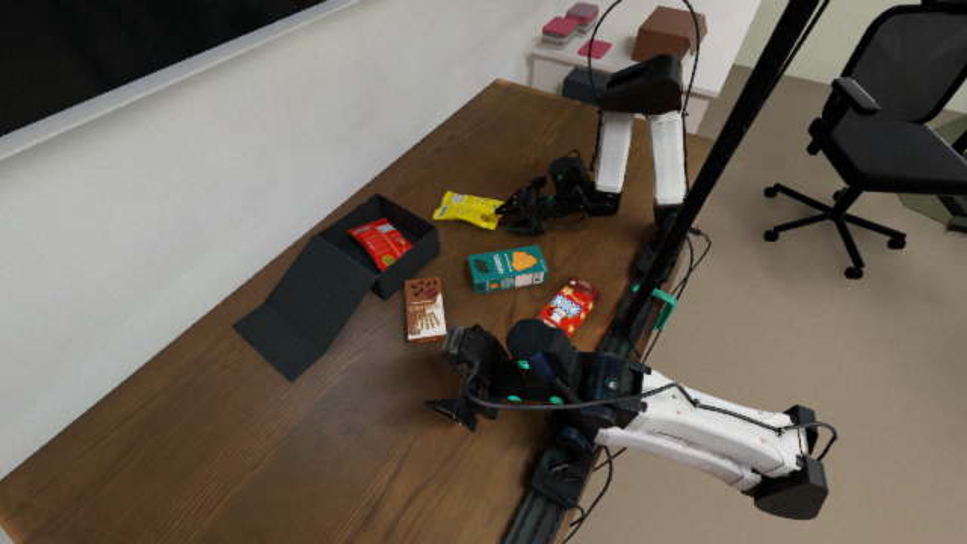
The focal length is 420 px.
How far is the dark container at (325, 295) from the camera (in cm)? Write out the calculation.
Physical span: about 43.5 cm
Edge pixels: (255, 349), (412, 213)
Apparent span = sqrt((412 - 255)^2 + (349 - 213)^2) = 208 px
Distance = focal length * physical span / apparent span = 420 * 43.5 / 208 = 87.8 cm
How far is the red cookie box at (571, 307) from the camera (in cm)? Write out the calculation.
Physical span: about 7.5 cm
Edge pixels: (554, 294), (584, 318)
Apparent span = sqrt((584 - 554)^2 + (318 - 294)^2) = 38 px
Distance = focal length * physical span / apparent span = 420 * 7.5 / 38 = 82.9 cm
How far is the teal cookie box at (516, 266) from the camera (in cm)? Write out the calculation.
Physical span: about 16.6 cm
Edge pixels: (469, 274), (545, 262)
Apparent span = sqrt((545 - 469)^2 + (274 - 262)^2) = 77 px
Distance = focal length * physical span / apparent span = 420 * 16.6 / 77 = 90.5 cm
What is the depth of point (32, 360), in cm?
71.9
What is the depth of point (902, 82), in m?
1.733
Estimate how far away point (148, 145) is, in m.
0.738
